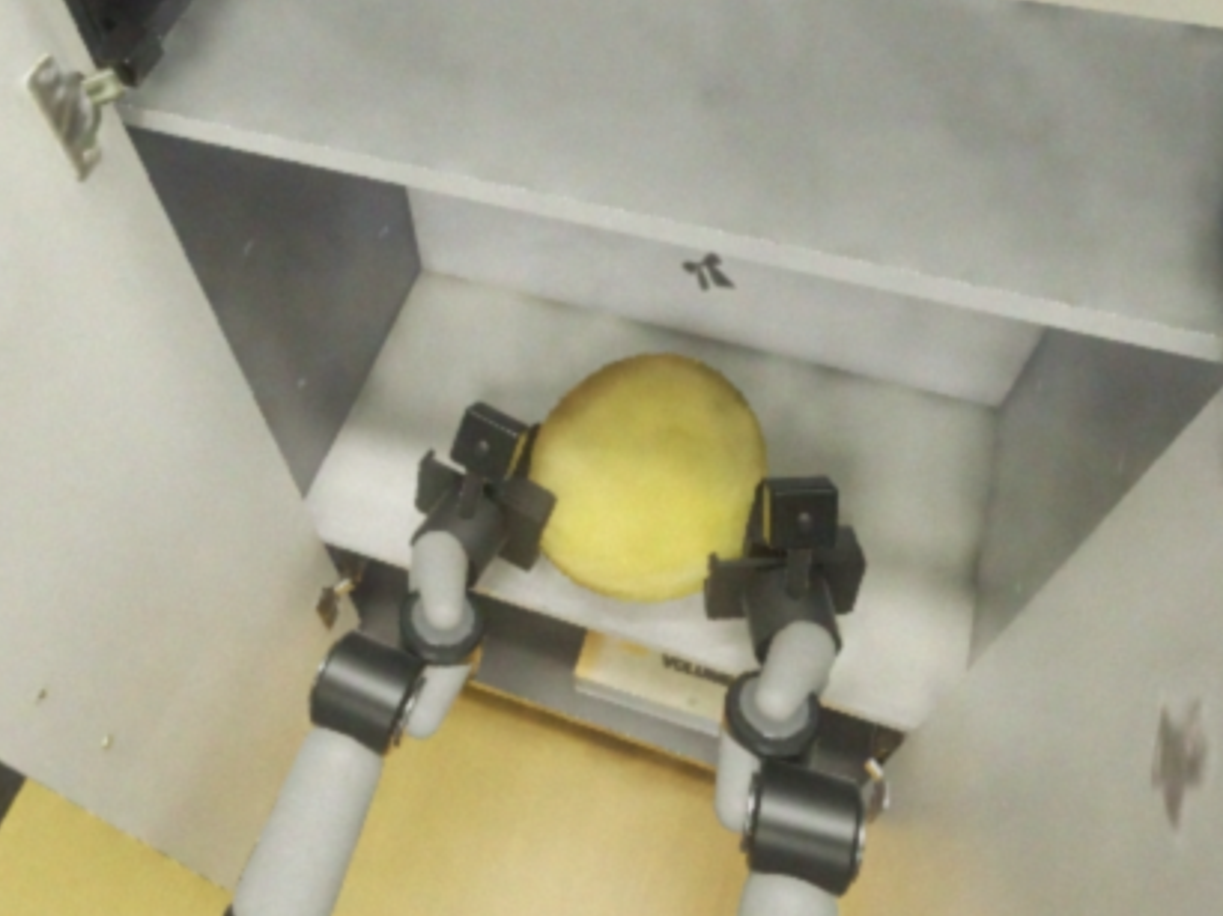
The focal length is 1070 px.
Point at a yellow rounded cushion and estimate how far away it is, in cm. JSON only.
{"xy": [624, 505], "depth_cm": 74.7}
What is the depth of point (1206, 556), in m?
0.37
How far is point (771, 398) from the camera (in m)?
0.92
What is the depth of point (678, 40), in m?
0.52
